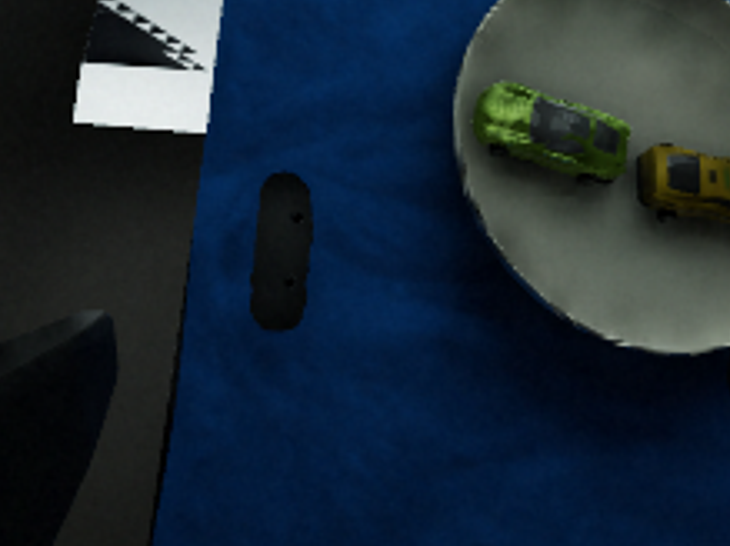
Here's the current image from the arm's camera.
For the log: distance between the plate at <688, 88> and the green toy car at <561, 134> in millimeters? 101 mm.
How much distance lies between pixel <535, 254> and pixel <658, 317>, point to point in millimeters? 67 mm.
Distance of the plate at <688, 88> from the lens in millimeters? 411 mm.
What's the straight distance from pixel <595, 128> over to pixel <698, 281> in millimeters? 93 mm.
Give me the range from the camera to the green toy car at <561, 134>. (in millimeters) 359 mm.
